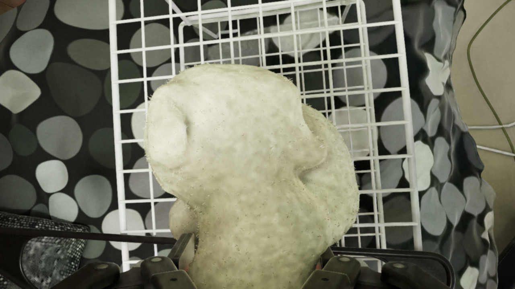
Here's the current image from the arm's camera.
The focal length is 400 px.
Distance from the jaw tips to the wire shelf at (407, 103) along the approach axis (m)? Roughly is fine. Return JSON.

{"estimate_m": 0.12}

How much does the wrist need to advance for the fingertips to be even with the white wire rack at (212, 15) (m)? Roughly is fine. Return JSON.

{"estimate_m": 0.33}

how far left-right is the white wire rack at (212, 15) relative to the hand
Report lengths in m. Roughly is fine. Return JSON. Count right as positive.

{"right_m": -0.06}

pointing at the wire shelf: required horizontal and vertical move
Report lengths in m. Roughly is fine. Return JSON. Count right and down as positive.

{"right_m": 0.12, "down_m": -0.08}

